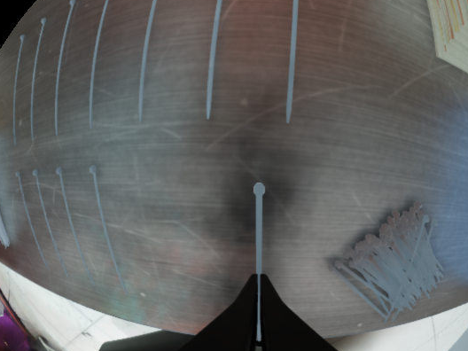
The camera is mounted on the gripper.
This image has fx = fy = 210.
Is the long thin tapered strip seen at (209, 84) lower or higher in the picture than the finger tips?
higher

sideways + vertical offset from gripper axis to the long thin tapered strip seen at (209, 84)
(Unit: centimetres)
2.5 centimetres left, 10.2 centimetres up

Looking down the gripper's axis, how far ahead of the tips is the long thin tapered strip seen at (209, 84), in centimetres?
approximately 2.7 centimetres

